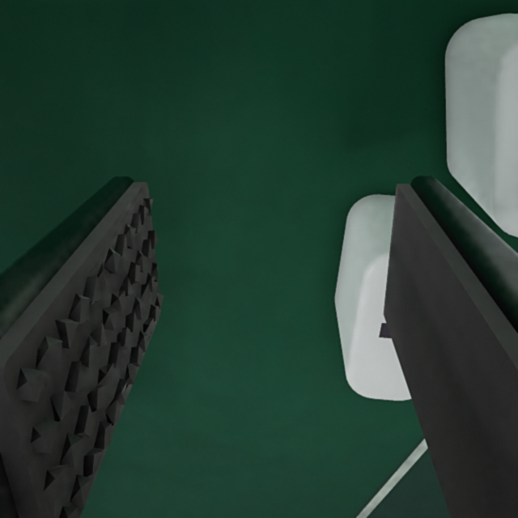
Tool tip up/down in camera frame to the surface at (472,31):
up
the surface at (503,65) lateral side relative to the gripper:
right
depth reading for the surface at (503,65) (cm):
11
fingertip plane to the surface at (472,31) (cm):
6
